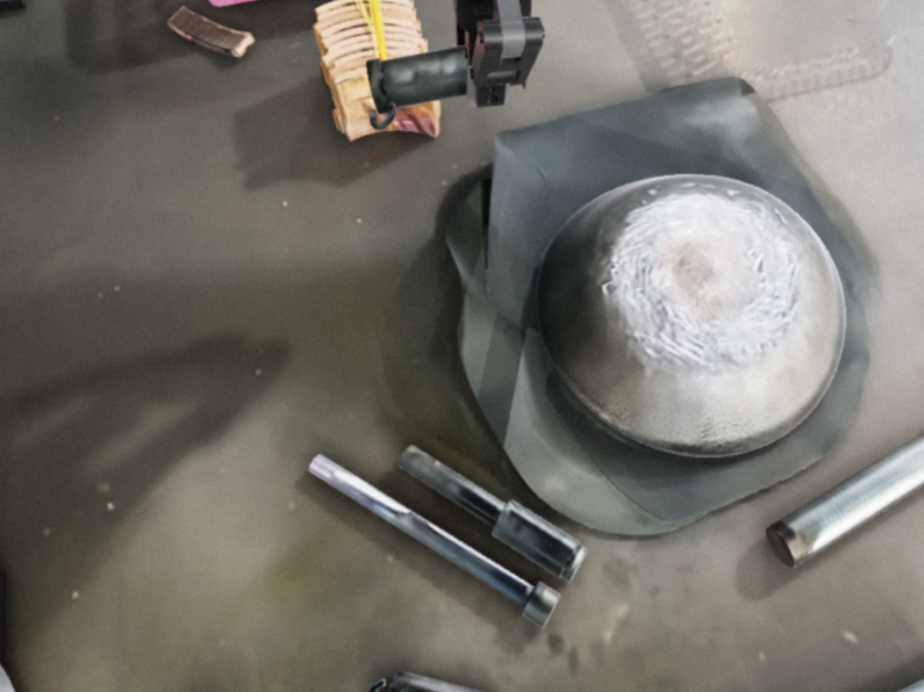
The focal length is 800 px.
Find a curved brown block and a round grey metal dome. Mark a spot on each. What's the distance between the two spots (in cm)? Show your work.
Curved brown block: pixel (200, 30), depth ~ 61.2 cm
Round grey metal dome: pixel (718, 261), depth ~ 48.2 cm
Gap across the image ~ 41.2 cm
Depth gap = 61.2 - 48.2 = 13.0 cm
Straight-line distance = sqrt(gap across the image**2 + depth gap**2) = sqrt(41.2**2 + 13.0**2) = 43.2 cm
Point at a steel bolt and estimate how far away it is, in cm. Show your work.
Position in the image: (422, 530)
Edges: (311, 461), (552, 611)
Apparent span = sqrt((552 - 311)**2 + (611 - 461)**2) = 284 px
Actual span ~ 15.8 cm
Distance = focal length * actual span / apparent span = 800 * 15.8 / 284 = 44.5 cm
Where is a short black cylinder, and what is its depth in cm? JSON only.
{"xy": [409, 88], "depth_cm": 41.7}
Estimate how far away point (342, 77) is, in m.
0.530
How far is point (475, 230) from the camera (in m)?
0.523
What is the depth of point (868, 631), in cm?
44.2
